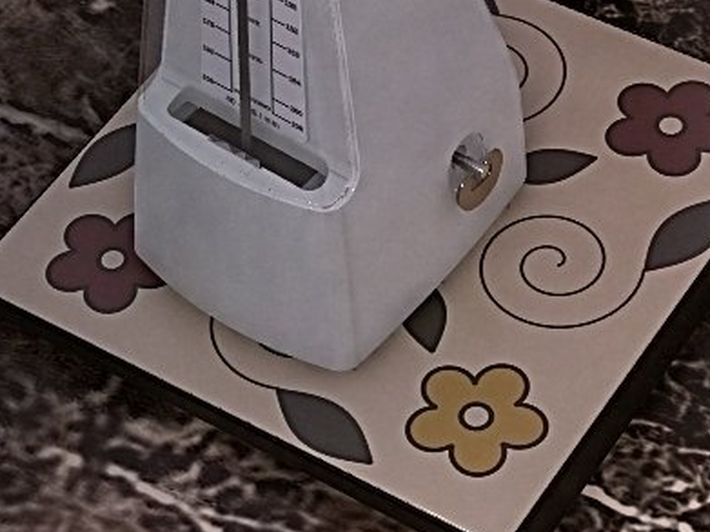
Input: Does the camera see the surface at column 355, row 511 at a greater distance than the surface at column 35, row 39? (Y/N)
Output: N
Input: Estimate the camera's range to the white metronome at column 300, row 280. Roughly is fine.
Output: 82 cm
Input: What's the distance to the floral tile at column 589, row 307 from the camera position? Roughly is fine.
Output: 85 cm
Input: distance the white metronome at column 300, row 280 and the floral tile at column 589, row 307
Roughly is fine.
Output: 9 cm
